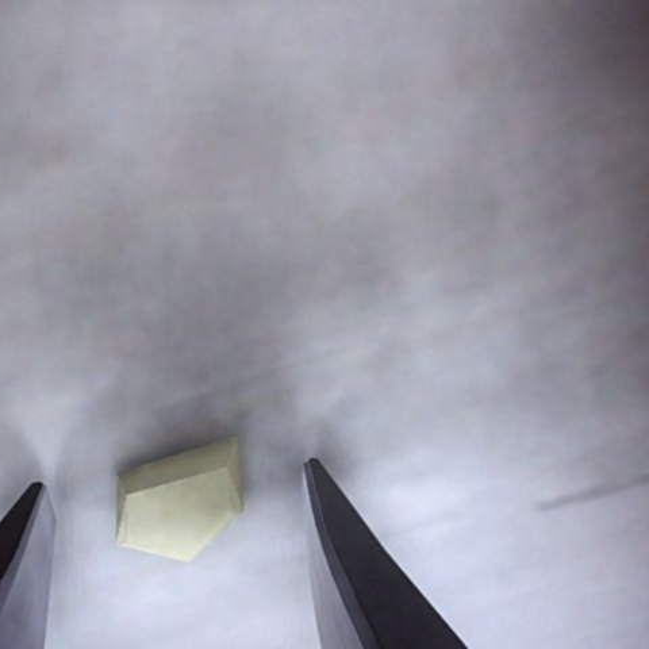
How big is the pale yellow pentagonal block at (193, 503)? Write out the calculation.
Actual size ~ 2.3 cm
Edge pixels: (116, 528), (241, 489)
Apparent size = sqrt((241 - 116)**2 + (528 - 489)**2) = 131 px
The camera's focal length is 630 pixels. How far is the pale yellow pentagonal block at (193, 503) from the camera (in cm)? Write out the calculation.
Depth = focal length * actual size / apparent size = 630 * 2.3 / 131 = 11.1 cm
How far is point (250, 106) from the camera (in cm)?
9.5
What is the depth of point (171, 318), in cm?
10.3
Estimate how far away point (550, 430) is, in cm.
11.2
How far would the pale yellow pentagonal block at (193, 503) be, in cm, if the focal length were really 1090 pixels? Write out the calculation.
Depth = focal length * actual size / apparent size = 1090 * 2.3 / 131 = 19.1 cm
